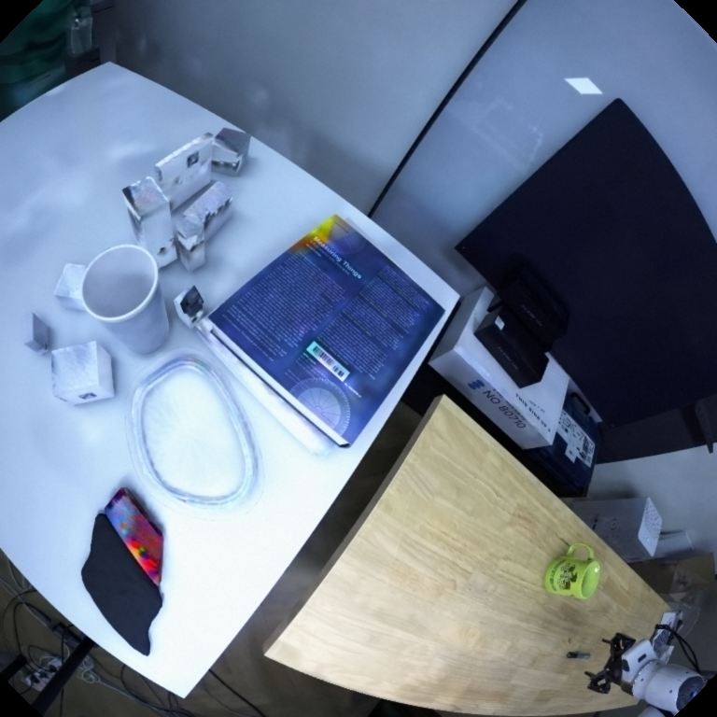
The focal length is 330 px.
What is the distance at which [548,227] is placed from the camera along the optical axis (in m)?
0.671

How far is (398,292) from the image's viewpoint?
17.19 inches

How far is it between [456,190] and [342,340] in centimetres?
65.0

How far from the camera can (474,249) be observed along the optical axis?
84.0 centimetres

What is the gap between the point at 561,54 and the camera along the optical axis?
365mm

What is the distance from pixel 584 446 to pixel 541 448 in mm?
248

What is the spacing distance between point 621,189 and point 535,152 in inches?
8.57

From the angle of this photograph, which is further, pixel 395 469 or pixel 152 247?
pixel 395 469

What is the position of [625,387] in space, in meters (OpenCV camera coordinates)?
(0.856, 0.094, 0.811)

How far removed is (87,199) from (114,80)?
49.2 centimetres

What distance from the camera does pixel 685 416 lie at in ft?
2.454

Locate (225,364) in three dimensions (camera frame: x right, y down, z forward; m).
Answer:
(-0.168, 0.008, 0.393)

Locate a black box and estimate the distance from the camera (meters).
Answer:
[506, 328], 0.749 meters

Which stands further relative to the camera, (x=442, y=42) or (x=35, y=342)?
(x=442, y=42)

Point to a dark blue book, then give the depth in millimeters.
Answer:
[293, 316], 371 millimeters

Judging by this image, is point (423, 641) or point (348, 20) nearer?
point (423, 641)

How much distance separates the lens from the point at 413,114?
67.8cm

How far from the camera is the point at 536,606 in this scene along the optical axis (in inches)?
19.05

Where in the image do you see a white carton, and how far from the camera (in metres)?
(480,385), 0.801 metres

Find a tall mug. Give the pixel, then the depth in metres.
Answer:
(131, 308), 0.352 metres

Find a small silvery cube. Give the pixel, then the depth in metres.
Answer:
(227, 153), 0.439 metres

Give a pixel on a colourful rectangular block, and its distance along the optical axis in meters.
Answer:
(138,546), 0.268 meters

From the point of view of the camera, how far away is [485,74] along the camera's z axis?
0.493 m
